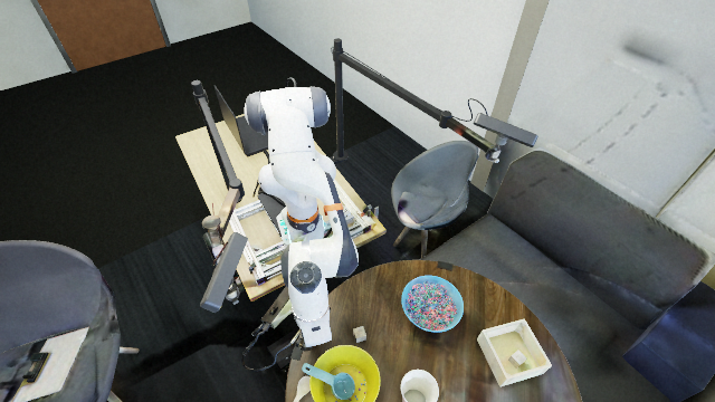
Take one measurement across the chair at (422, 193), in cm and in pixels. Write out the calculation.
Real size ≈ 43.8 cm
Edges: (392, 186), (466, 204)
Size in the image = √((466 − 392)² + (204 − 186)²) = 76 px
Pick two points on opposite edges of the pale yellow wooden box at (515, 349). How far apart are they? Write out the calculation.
Real size ≈ 14.6 cm
Edges: (488, 363), (537, 340)
Size in the image = √((537 − 488)² + (363 − 340)²) = 54 px
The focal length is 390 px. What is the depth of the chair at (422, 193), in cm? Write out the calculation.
Depth = focal length × real size ÷ size in the image = 390 × 43.8 ÷ 76 = 224.8 cm
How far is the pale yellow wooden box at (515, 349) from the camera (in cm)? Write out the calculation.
Depth = focal length × real size ÷ size in the image = 390 × 14.6 ÷ 54 = 105.4 cm
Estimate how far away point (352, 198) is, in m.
1.76
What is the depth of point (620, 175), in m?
2.07
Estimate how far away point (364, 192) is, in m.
2.95
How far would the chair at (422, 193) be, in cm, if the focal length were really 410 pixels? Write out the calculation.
Depth = focal length × real size ÷ size in the image = 410 × 43.8 ÷ 76 = 236.3 cm
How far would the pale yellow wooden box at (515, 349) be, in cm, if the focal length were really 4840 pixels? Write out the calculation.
Depth = focal length × real size ÷ size in the image = 4840 × 14.6 ÷ 54 = 1308.6 cm
